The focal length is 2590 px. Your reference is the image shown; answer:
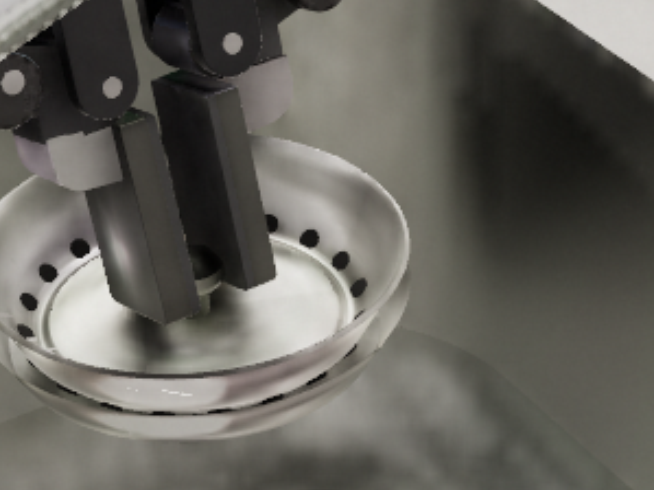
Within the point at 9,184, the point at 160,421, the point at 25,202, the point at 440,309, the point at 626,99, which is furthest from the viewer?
the point at 440,309

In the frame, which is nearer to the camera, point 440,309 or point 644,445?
point 644,445

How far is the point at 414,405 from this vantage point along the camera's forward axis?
24.25 inches

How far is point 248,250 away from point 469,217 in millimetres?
144

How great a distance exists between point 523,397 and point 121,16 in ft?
0.639

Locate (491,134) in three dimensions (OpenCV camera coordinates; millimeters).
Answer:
(36, -24, 572)

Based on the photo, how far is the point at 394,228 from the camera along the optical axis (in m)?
0.462

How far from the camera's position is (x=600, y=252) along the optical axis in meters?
0.548

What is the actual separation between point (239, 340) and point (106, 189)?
3.6 centimetres

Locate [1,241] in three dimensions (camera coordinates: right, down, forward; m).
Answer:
(-0.059, -0.001, 0.468)

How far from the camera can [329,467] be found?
2.014ft

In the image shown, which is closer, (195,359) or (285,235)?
(195,359)

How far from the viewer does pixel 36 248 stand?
477mm

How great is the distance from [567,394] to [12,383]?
0.125 meters

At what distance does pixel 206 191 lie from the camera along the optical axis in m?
0.455

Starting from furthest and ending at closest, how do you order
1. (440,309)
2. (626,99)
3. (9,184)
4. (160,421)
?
1. (440,309)
2. (9,184)
3. (626,99)
4. (160,421)

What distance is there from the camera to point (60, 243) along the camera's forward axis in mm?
481

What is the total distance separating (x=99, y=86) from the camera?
43.1cm

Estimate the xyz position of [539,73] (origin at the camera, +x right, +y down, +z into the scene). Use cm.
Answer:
(4.5, -3.6, 54.9)

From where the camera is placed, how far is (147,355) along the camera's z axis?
17.90 inches

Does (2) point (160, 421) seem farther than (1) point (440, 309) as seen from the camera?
No

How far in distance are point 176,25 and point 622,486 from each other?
17.5 centimetres

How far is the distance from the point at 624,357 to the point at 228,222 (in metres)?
0.131
